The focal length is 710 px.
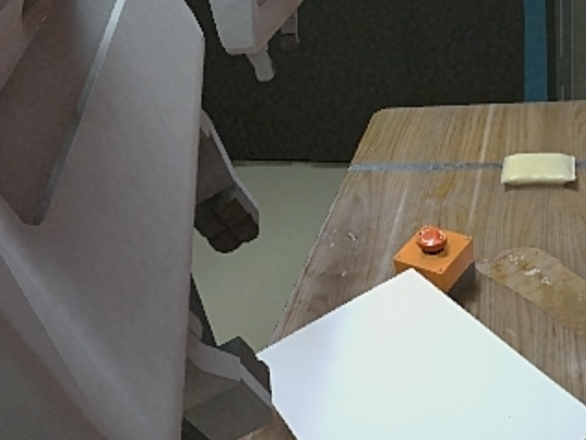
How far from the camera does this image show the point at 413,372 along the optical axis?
0.674 metres

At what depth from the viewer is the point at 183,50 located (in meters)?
0.223

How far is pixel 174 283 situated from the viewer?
0.452 ft

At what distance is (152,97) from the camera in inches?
7.02

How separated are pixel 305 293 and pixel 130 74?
0.779 meters

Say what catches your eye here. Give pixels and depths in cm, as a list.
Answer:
- brownish clear adhesive wrap [540, 268]: 87.0 cm

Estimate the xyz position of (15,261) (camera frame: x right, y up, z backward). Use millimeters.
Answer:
(-34, -5, -91)

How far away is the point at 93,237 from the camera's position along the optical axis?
121mm

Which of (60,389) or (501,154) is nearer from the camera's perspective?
(60,389)

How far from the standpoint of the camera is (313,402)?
0.672 meters

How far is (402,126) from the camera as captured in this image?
126.8 cm

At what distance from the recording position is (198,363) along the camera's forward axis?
150 mm

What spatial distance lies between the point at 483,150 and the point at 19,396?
1116 millimetres

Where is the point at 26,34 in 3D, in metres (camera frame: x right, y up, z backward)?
(-0.050, 0.035, -0.135)

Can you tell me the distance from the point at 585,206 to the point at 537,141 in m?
0.199

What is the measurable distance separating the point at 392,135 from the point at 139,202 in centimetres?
113.3
